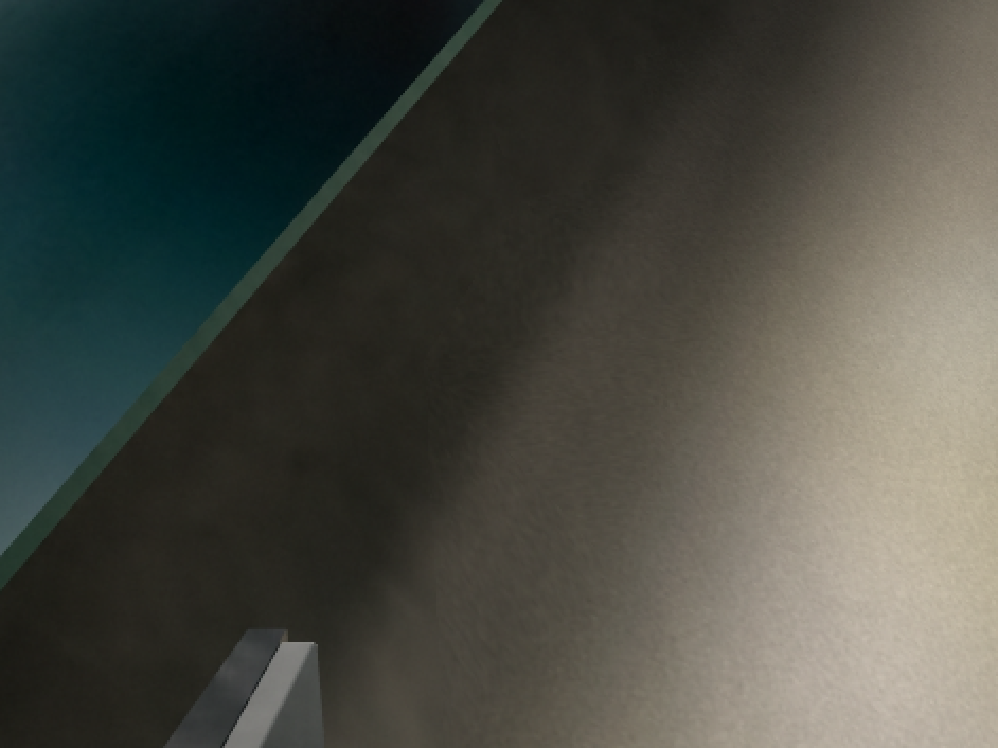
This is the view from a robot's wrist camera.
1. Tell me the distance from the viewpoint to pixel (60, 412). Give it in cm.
43.4 centimetres
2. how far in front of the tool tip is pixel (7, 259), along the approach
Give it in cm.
33.0 centimetres
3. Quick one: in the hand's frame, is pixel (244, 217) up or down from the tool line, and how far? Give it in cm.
Down 2.2 centimetres
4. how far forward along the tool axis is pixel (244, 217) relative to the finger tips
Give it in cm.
38.6 centimetres
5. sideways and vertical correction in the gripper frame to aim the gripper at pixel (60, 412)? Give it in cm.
Left 19.1 centimetres, down 6.2 centimetres
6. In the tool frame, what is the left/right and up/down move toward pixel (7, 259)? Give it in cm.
Left 21.8 centimetres, down 2.5 centimetres
